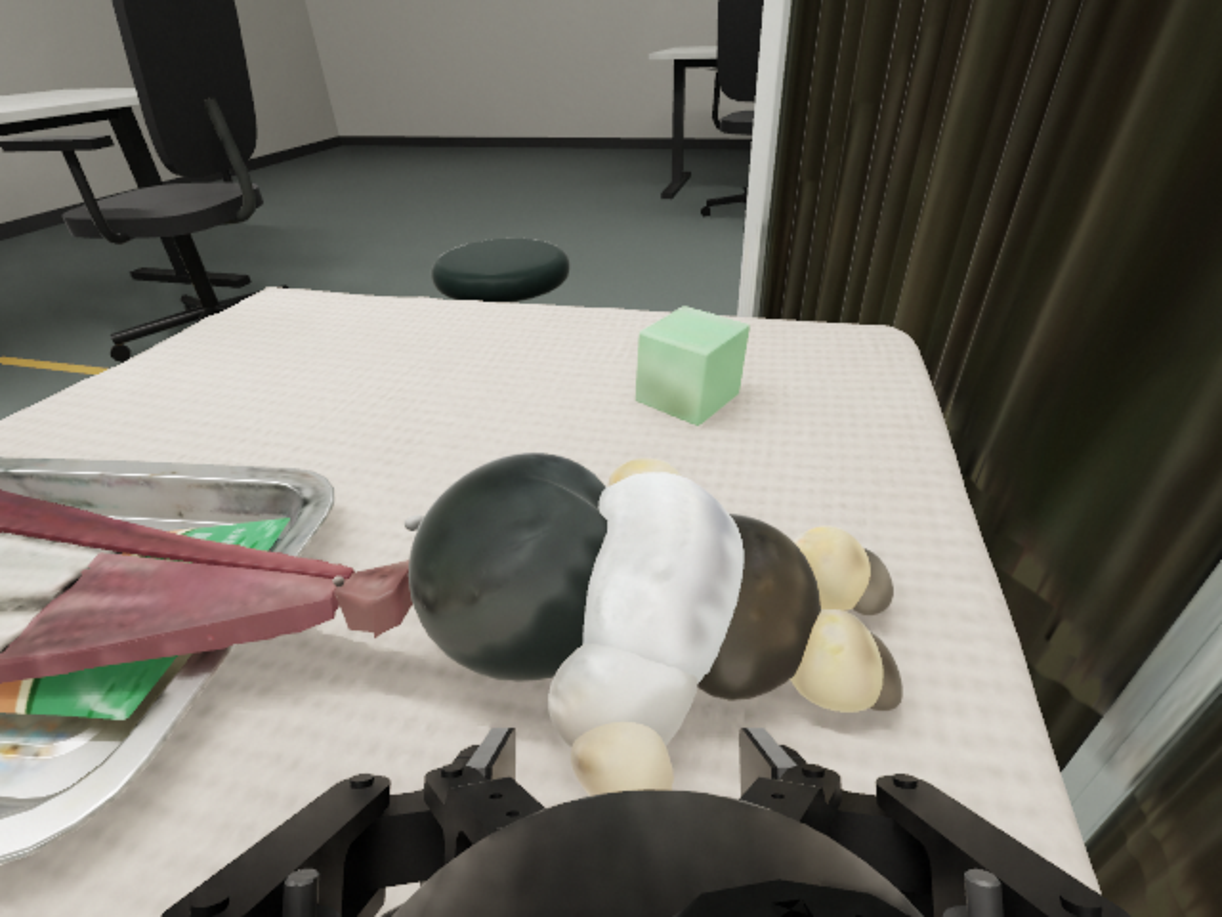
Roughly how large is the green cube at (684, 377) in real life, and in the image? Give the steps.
Actual span ~ 7.2 cm
Edge pixels: (674, 416), (703, 311)
Apparent span = sqrt((703 - 674)**2 + (416 - 311)**2) = 109 px
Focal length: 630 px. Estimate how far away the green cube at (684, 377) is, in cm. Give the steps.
Depth = focal length * actual span / apparent span = 630 * 7.2 / 109 = 41.6 cm
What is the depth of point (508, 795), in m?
0.118
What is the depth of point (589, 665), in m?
0.198
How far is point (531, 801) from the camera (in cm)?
11.5
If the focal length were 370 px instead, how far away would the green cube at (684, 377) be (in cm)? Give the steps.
Depth = focal length * actual span / apparent span = 370 * 7.2 / 109 = 24.4 cm
